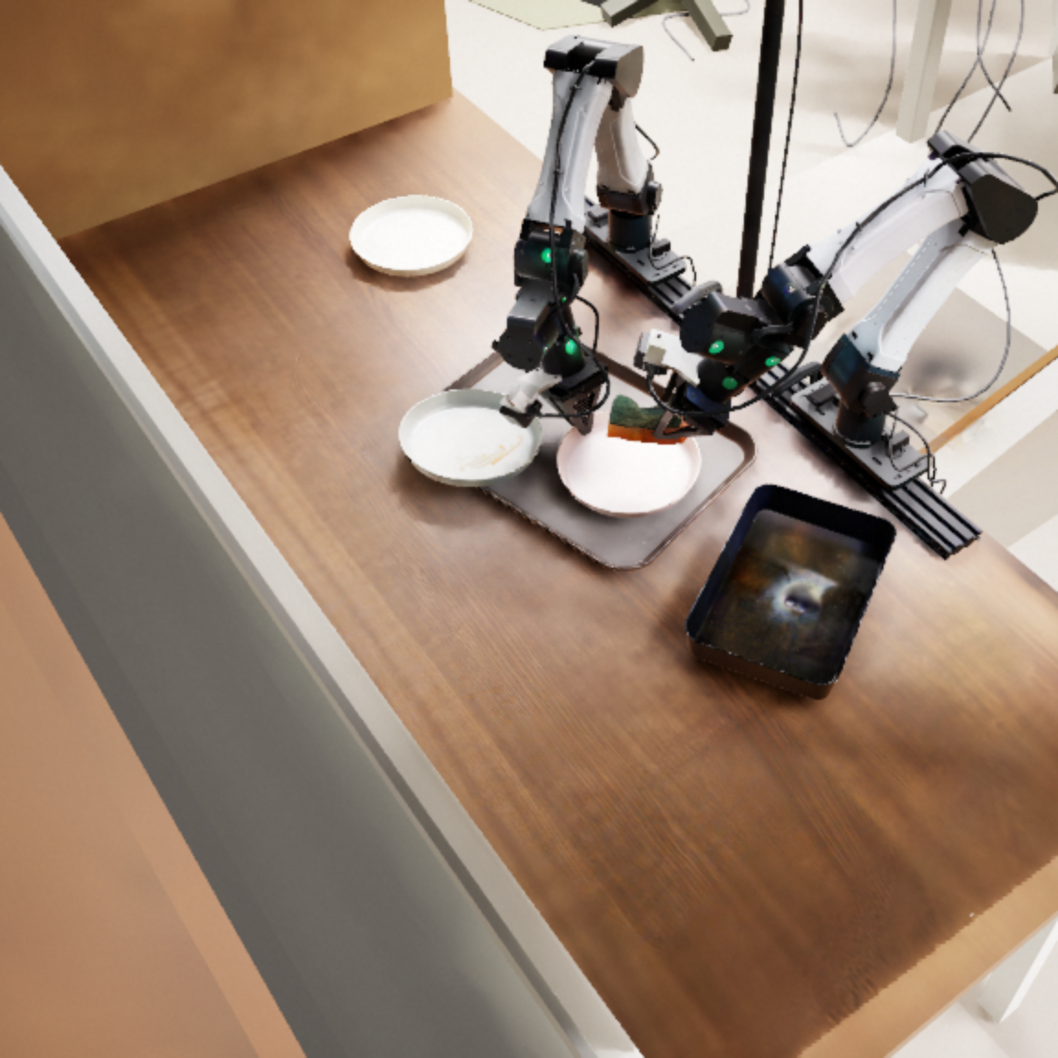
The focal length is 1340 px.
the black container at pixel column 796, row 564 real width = 0.6 feet
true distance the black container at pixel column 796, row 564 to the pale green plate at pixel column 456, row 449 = 1.5 feet
